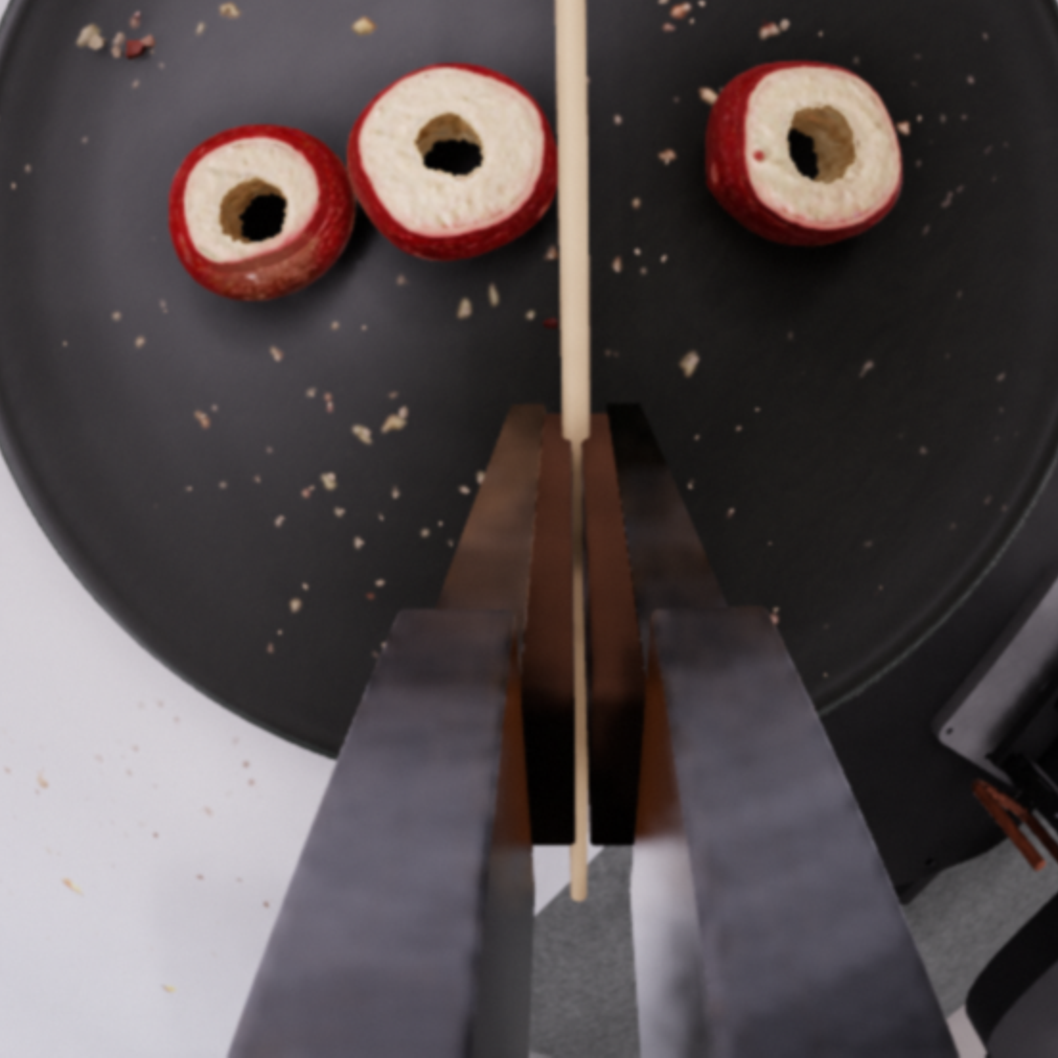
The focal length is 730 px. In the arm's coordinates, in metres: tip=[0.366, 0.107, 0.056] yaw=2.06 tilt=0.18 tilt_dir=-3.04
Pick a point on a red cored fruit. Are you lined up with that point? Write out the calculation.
Red cored fruit: pixel (485, 119)
Spot straight below the gripper: (558, 414)
Gap right in the image ≈ -0.010 m
Gap up in the image ≈ 0.046 m
Image right, in the arm's axes = (cos(yaw), sin(yaw)) = (cos(2.06), sin(2.06)) = (-0.470, 0.883)
Image up, in the arm's axes = (-sin(yaw), cos(yaw)) = (-0.883, -0.470)
Move = gap right × image right + gap up × image up = -0.010 × (-0.470, 0.883) + 0.046 × (-0.883, -0.470) = (-0.036, -0.030) m
Target = tip + move = (0.366, 0.107) + (-0.036, -0.030) = (0.330, 0.077) m
Distance to move = √((-0.036)² + (-0.030)²) = 0.047 m
Lined up (within 0.02 m)? 0.047 ≥ 0.02, so no
